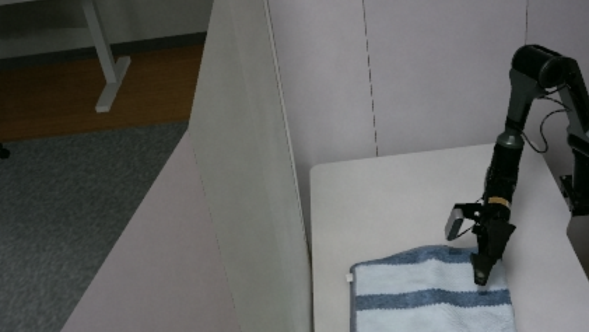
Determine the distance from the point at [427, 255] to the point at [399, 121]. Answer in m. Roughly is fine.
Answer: 0.5
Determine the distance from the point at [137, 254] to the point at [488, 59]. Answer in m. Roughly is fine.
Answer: 1.6
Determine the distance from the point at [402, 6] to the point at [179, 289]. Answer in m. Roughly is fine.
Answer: 1.4
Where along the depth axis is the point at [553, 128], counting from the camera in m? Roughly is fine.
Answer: 2.1
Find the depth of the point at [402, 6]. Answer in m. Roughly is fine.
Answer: 1.8
